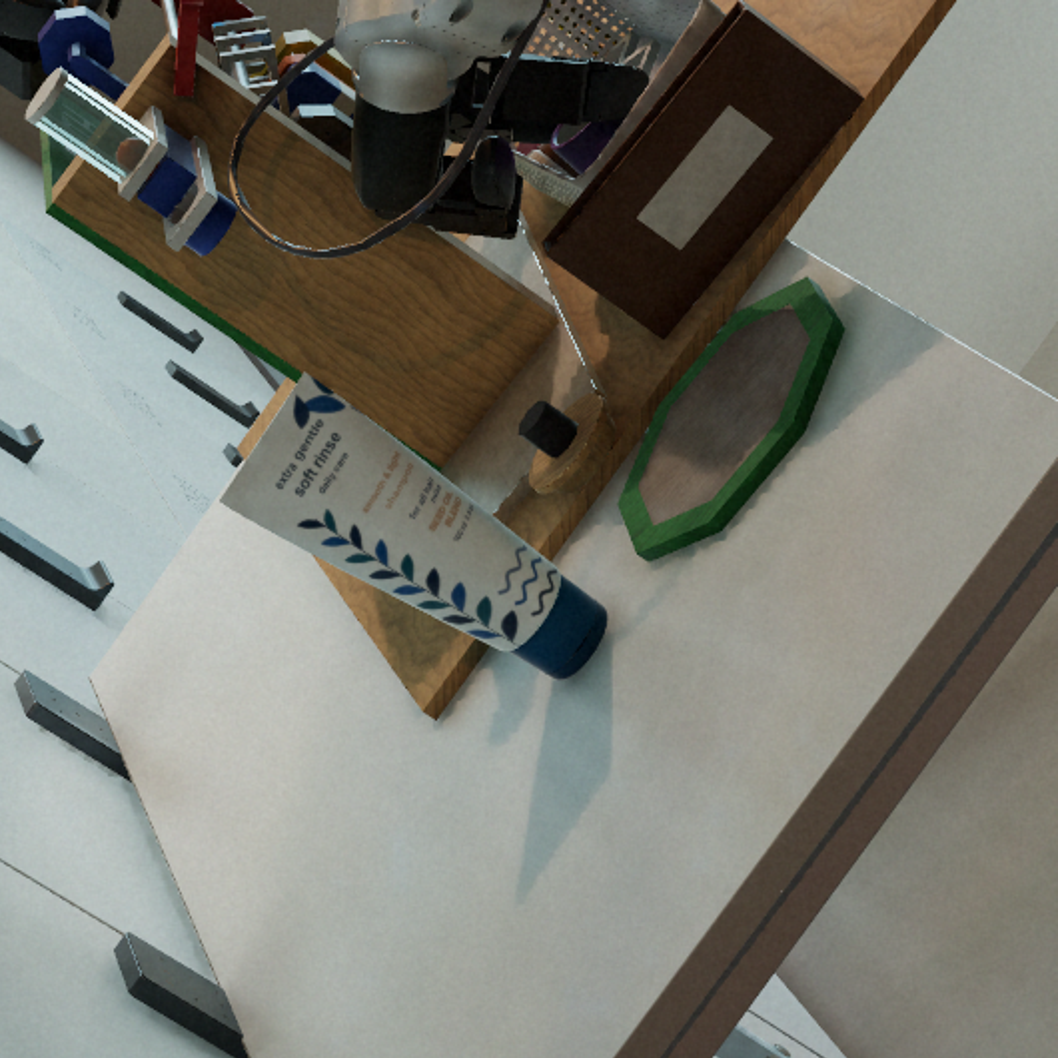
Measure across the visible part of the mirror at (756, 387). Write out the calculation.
Real size ≈ 12.2 cm
Edge pixels: (631, 539), (829, 301)
Size in pixels = √((829 − 631)² + (539 − 301)²) = 310 px
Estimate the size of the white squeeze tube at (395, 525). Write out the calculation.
Real size ≈ 15.6 cm
Edge pixels: (261, 436), (591, 656)
Size in pixels = √((591 − 261)² + (656 − 436)²) = 397 px
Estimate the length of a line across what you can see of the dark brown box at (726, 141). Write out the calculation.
Real size ≈ 13.1 cm
Edge pixels: (602, 295), (804, 46)
Size in pixels = √((804 − 602)² + (295 − 46)²) = 321 px
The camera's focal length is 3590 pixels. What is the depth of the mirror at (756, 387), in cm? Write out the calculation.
Distance from the camera = focal length × real size / size in pixels = 3590 × 12.2 / 310 = 141.3 cm
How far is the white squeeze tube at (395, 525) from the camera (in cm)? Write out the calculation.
Distance from the camera = focal length × real size / size in pixels = 3590 × 15.6 / 397 = 141.1 cm
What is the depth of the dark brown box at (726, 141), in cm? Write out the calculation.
Distance from the camera = focal length × real size / size in pixels = 3590 × 13.1 / 321 = 146.5 cm
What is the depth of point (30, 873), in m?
1.55
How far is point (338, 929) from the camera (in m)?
1.47
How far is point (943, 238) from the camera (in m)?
3.28
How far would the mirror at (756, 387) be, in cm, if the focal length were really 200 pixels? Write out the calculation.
Distance from the camera = focal length × real size / size in pixels = 200 × 12.2 / 310 = 7.9 cm
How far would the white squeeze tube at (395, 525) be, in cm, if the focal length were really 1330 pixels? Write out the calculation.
Distance from the camera = focal length × real size / size in pixels = 1330 × 15.6 / 397 = 52.3 cm
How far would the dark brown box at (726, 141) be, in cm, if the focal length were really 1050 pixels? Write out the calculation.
Distance from the camera = focal length × real size / size in pixels = 1050 × 13.1 / 321 = 42.9 cm
